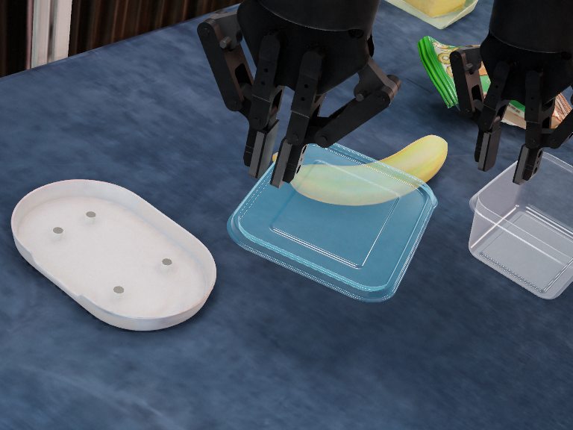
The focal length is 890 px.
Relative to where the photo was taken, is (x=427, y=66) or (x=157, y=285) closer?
(x=157, y=285)

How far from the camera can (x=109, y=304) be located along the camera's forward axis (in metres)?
0.626

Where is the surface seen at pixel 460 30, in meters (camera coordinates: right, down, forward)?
(0.223, -0.236, 1.141)

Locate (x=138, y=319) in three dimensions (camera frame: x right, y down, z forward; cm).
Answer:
(-10.0, 7.1, 60.0)

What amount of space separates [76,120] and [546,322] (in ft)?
1.441

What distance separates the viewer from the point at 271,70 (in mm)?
532

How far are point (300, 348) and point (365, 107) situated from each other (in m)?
0.195

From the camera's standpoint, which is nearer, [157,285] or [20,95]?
[157,285]

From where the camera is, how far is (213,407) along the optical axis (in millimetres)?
576

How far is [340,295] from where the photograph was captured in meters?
0.689

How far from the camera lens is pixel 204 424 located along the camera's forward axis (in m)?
0.565

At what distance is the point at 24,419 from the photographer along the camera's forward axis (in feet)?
1.765

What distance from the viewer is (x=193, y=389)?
58.5 cm

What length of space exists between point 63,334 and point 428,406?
255mm

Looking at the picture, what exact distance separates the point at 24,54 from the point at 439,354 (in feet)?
1.640

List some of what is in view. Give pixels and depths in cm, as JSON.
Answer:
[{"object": "white oval tray", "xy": [166, 281], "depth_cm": 65.6}]

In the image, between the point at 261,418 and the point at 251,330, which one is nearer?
the point at 261,418

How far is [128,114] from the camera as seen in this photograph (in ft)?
2.697
